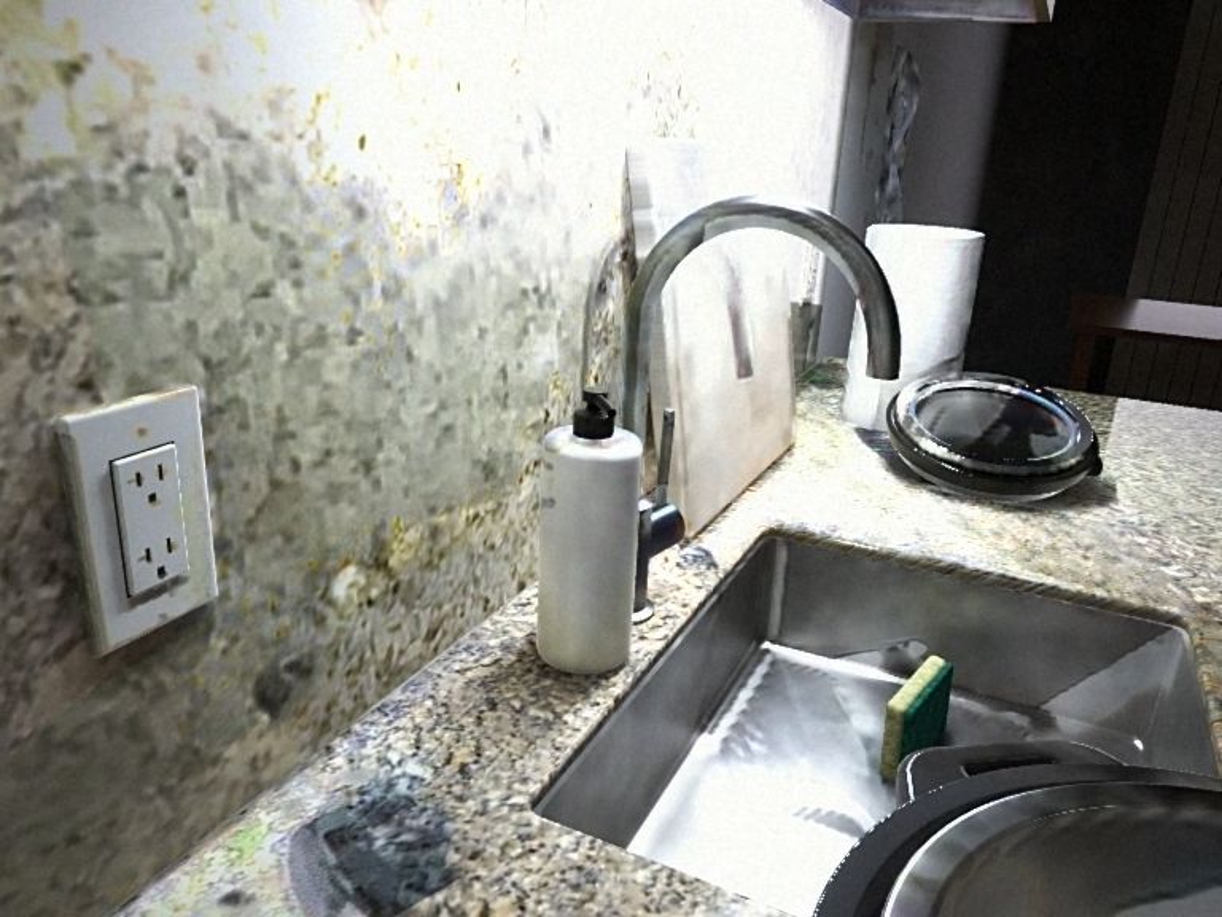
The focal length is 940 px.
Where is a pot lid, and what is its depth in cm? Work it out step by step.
Position in the image: (931, 427)
Edges: (889, 437), (1097, 437)
Span in the image = 1097 − 889 = 208 px
Physical span ≈ 23.9 cm
Distance = focal length × physical span ÷ span in the image = 940 × 23.9 ÷ 208 = 108.0 cm
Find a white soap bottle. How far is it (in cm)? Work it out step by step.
Position in the image: (576, 588)
Edges: (585, 673), (594, 386)
Span in the image = √((594 − 585)² + (673 − 386)²) = 287 px
Physical span ≈ 21.3 cm
Distance = focal length × physical span ÷ span in the image = 940 × 21.3 ÷ 287 = 69.8 cm
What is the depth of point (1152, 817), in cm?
27.1
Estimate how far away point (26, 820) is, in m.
0.423
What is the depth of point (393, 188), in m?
0.572
